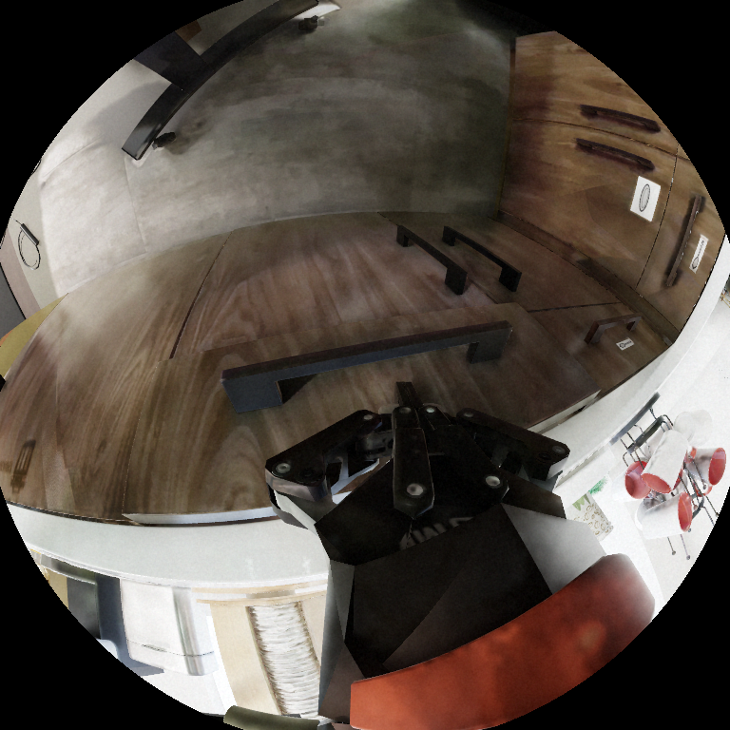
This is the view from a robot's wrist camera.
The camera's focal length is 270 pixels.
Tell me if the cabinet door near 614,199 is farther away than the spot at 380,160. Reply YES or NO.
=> NO
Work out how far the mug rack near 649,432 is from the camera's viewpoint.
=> 329 millimetres
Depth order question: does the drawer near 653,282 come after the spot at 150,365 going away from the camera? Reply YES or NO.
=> YES
